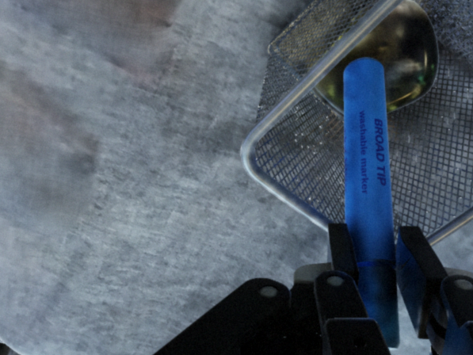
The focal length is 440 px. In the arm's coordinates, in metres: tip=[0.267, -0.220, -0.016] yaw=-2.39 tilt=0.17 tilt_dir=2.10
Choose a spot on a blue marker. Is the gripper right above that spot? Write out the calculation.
Blue marker: pixel (363, 112)
Spot straight below the gripper: (366, 229)
Error right in the image: about -0.002 m
Error up in the image: about 0.040 m
Image right, in the arm's axes = (cos(yaw), sin(yaw)) = (cos(-2.39), sin(-2.39)) = (-0.731, -0.683)
Image up, in the arm's axes = (-sin(yaw), cos(yaw)) = (0.683, -0.731)
Move = error right * image right + error up * image up = -0.002 * (-0.731, -0.683) + 0.040 * (0.683, -0.731) = (0.029, -0.028) m
New position = tip + move = (0.267, -0.220) + (0.029, -0.028) = (0.296, -0.248) m
Length of the move = sqrt(0.029^2 + (-0.028)^2) = 0.040 m
Lined up (within 0.02 m)? 0.040 >= 0.02, so no
